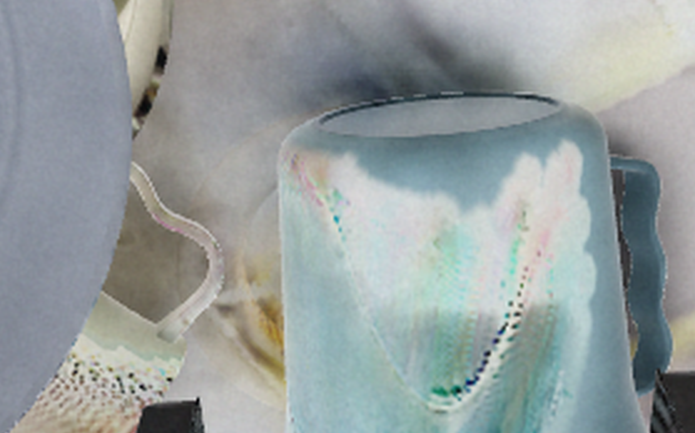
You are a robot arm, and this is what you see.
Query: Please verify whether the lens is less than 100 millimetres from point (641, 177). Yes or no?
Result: No
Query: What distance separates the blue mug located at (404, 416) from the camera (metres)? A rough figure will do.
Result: That's 0.21 metres.
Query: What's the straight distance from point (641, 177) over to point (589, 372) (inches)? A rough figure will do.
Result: Straight line: 3 inches.
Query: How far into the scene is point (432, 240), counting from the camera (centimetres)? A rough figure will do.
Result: 20 centimetres or so.
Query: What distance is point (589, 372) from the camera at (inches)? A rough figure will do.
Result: 8 inches.
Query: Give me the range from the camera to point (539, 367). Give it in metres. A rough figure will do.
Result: It's about 0.21 metres away.
